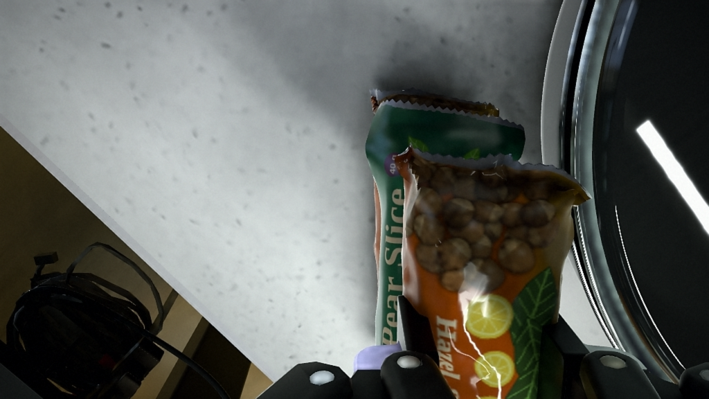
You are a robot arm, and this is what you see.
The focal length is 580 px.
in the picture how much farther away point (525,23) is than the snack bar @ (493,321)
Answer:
84 mm
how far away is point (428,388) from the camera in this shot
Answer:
110 mm
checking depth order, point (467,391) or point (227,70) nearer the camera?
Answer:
Point (467,391)
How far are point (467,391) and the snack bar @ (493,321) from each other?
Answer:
21 mm
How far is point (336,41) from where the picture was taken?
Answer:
227 mm
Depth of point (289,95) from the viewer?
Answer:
232 mm
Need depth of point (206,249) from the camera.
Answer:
246 mm
